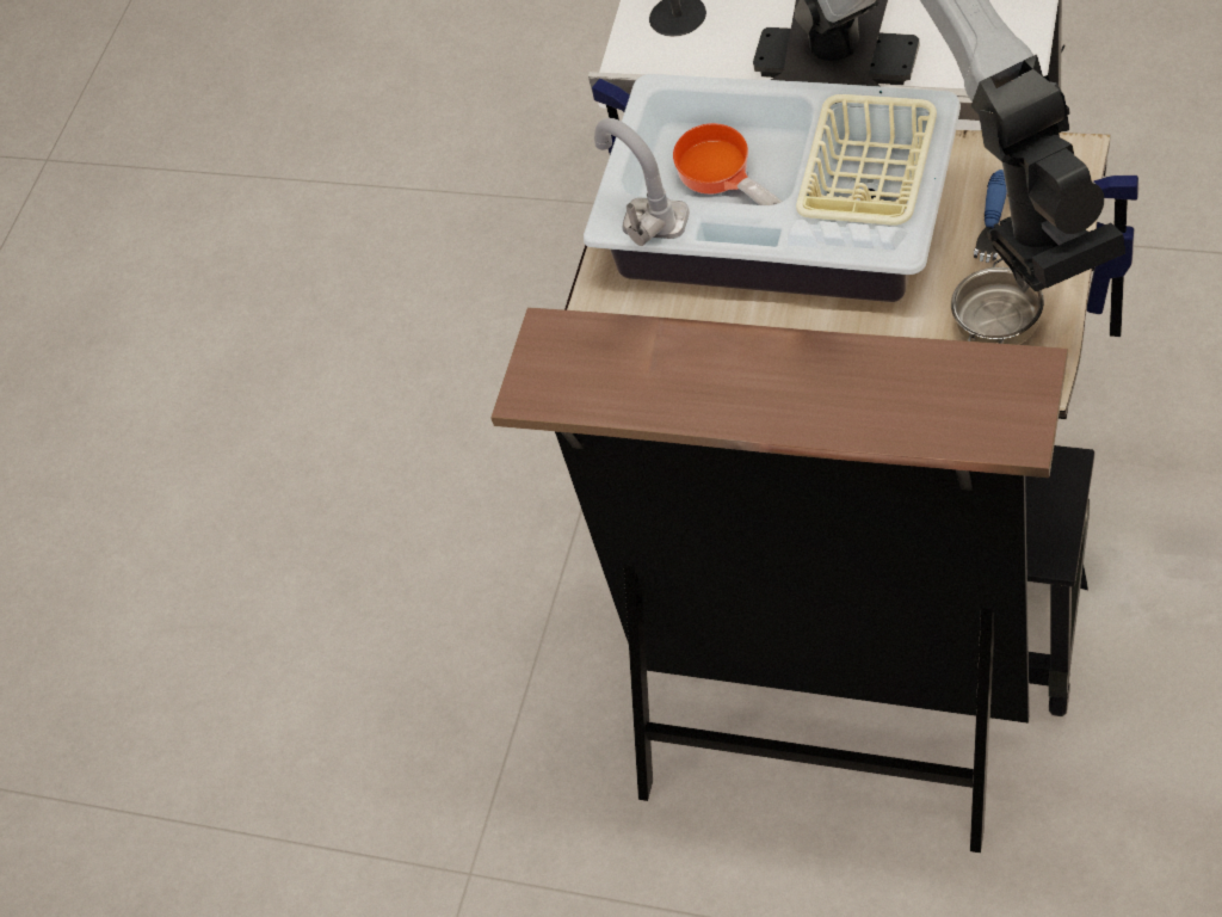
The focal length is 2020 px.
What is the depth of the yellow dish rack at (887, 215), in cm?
238.9
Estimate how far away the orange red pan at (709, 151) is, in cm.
237.8
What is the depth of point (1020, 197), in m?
2.082
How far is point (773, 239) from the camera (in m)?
2.298
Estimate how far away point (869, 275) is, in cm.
225.0
